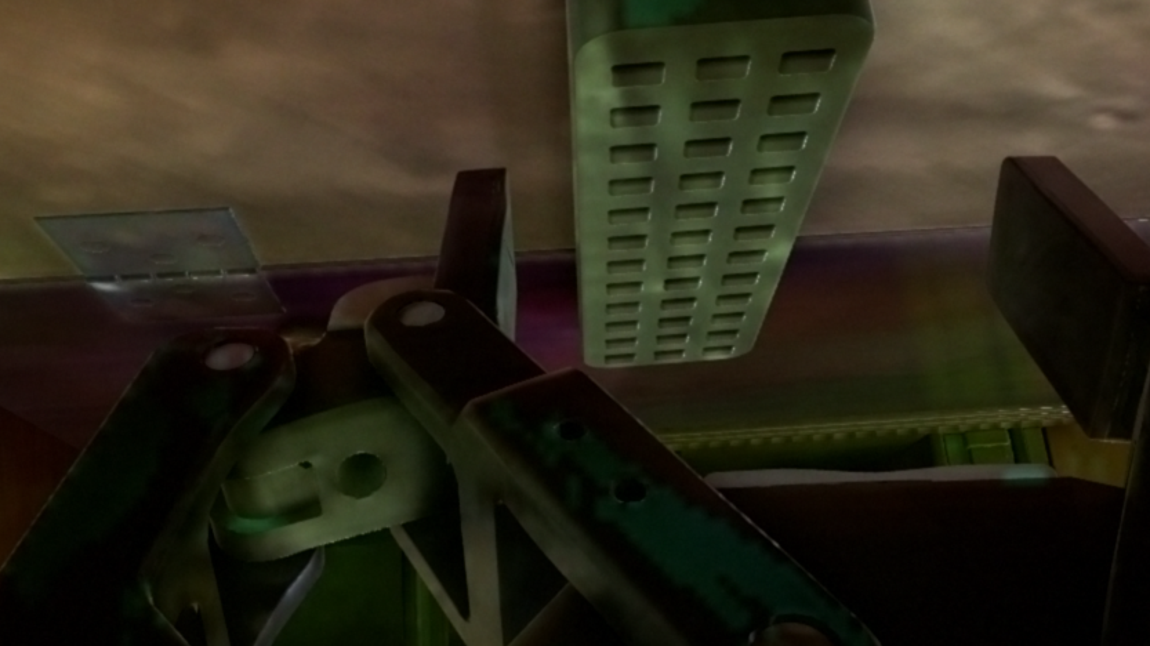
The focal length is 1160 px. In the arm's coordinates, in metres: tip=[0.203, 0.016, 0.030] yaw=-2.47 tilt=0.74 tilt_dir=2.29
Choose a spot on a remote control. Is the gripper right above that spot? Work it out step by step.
Remote control: pixel (718, 196)
Where the gripper would land: (727, 77)
Gap right in the picture ≈ 0.003 m
Gap up in the picture ≈ -0.046 m
Picture right, in the arm's axes = (cos(yaw), sin(yaw)) = (cos(-2.47), sin(-2.47)) = (-0.783, -0.622)
Picture up, in the arm's axes = (-sin(yaw), cos(yaw)) = (0.622, -0.783)
Move = gap right × picture right + gap up × picture up = 0.003 × (-0.783, -0.622) + (-0.046) × (0.622, -0.783) = (-0.031, 0.034) m
Goal = tip + move = (0.203, 0.016) + (-0.031, 0.034) = (0.172, 0.050) m
Distance to move = √((-0.031)² + 0.034²) = 0.046 m
Lined up (within 0.02 m)? 0.046 ≥ 0.02, so no
